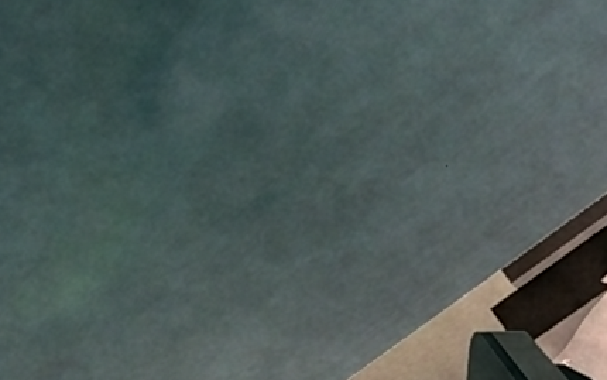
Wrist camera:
From the viewpoint of this photo, the spot at column 102, row 101 is 239 millimeters away.
When the spot at column 295, row 283 and the spot at column 291, row 92 are compared by camera distance, the farther is the spot at column 295, row 283.
The spot at column 371, row 351 sits 437 millimeters from the camera.
